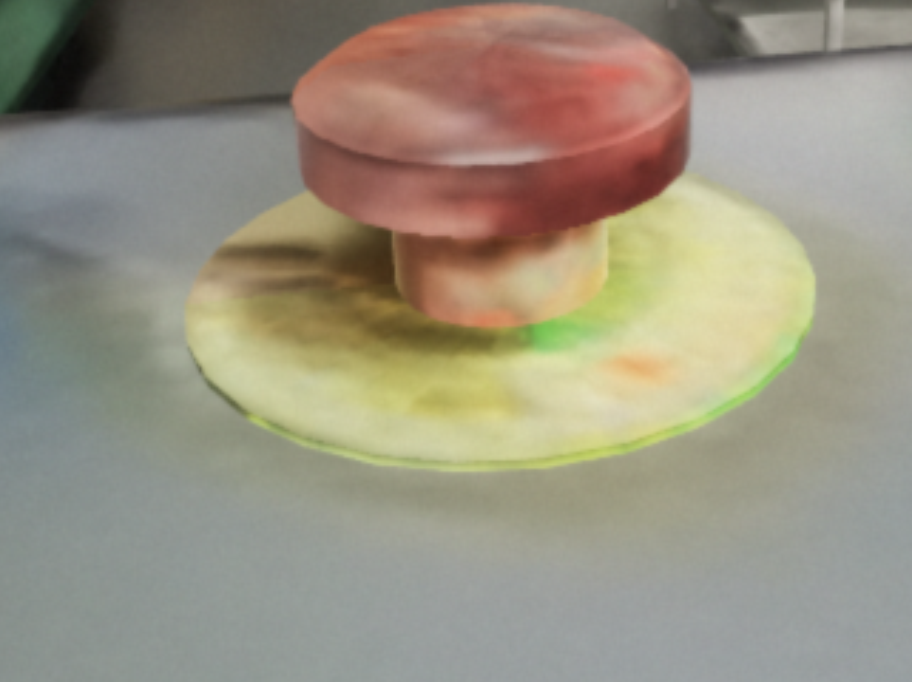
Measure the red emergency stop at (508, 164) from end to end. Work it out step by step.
Physical span ~ 3.6 cm
Edge pixels: (299, 164), (684, 164)
Span in the image = 684 - 299 = 385 px
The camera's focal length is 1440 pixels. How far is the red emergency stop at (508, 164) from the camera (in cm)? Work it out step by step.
Depth = focal length * physical span / span in the image = 1440 * 3.6 / 385 = 13.5 cm
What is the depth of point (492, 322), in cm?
14.0
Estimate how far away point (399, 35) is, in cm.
14.5
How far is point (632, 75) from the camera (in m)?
0.134
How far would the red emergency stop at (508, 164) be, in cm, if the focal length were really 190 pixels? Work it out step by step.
Depth = focal length * physical span / span in the image = 190 * 3.6 / 385 = 1.8 cm
